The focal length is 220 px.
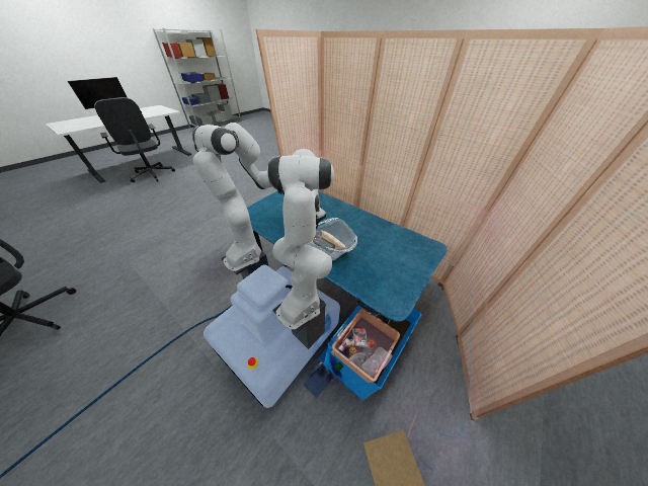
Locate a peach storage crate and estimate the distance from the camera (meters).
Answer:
(373, 371), 1.128 meters

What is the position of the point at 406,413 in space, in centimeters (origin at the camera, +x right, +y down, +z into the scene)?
(50.7, 104.7, 135.1)

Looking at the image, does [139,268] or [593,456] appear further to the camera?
[139,268]

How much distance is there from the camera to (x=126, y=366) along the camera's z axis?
5.035 feet

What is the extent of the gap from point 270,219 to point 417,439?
5.397 feet

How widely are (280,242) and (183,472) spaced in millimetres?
1378

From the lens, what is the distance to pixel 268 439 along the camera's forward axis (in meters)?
1.258

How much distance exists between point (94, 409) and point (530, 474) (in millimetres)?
2518

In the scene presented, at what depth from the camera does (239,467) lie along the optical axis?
3.862ft

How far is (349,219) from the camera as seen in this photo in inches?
64.37

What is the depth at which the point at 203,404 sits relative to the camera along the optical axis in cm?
137.7

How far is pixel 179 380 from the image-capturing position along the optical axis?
1.474 metres

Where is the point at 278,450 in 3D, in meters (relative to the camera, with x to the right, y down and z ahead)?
(-0.251, 1.155, 1.227)

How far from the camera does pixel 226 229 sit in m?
2.634

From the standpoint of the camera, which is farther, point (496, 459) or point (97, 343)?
point (97, 343)

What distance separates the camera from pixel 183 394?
55.73 inches

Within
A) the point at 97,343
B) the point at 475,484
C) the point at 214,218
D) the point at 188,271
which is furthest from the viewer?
the point at 214,218

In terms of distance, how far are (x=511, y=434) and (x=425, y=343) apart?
615 millimetres
